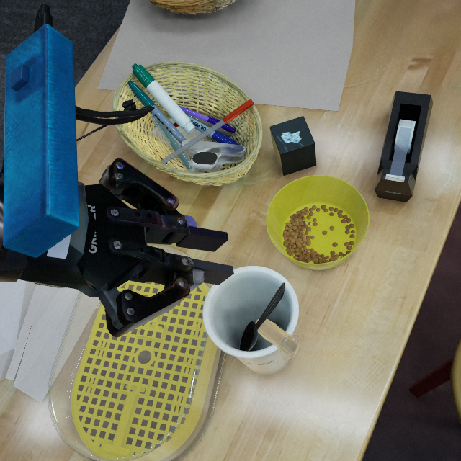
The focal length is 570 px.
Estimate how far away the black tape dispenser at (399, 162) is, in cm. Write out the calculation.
Real span ≈ 13.7 cm
Edges: (392, 200), (414, 92)
Span in the image = √((414 - 392)² + (200 - 92)²) = 110 px
Depth = focal length × real span / span in the image = 570 × 13.7 / 110 = 71.0 cm
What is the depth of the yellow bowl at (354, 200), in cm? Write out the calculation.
Real span ≈ 11.8 cm
Edges: (283, 254), (352, 185)
Span in the image = √((352 - 283)² + (254 - 185)²) = 98 px
Depth = focal length × real span / span in the image = 570 × 11.8 / 98 = 68.6 cm
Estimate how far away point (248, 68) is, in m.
0.855
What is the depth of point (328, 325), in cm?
65.2
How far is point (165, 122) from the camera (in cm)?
78.7
